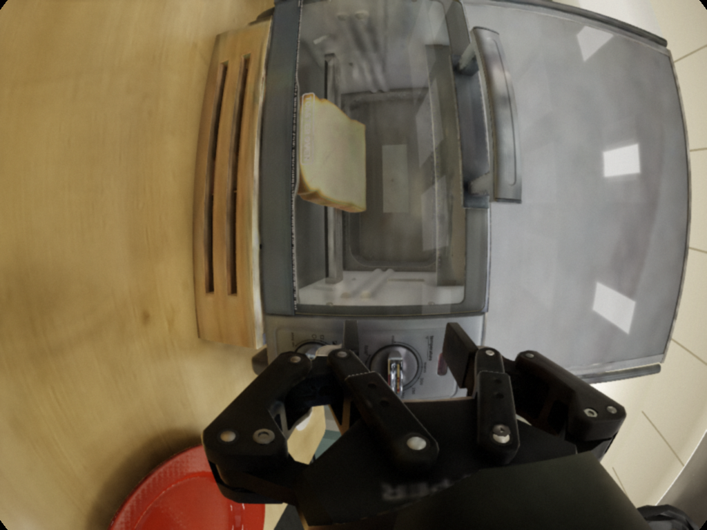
**Question:** Tell me how far into the scene the spot at pixel x=135, y=437 sits, measured from the camera.
(A) 30.1 cm
(B) 57.6 cm
(C) 15.7 cm
**Answer:** C

**Question:** Tell me how far into the scene the spot at pixel x=187, y=114 sits, measured from the camera.
(A) 21.0 cm
(B) 12.5 cm
**Answer:** A

**Question:** Tell me how far into the scene the slotted wooden board at x=245, y=41 sits, measured from the camera.
(A) 21.1 cm
(B) 11.6 cm
**Answer:** A

**Question:** Tell me how far into the scene the spot at pixel x=496, y=295 sits, measured from the camera.
(A) 66.3 cm
(B) 127.9 cm
**Answer:** A

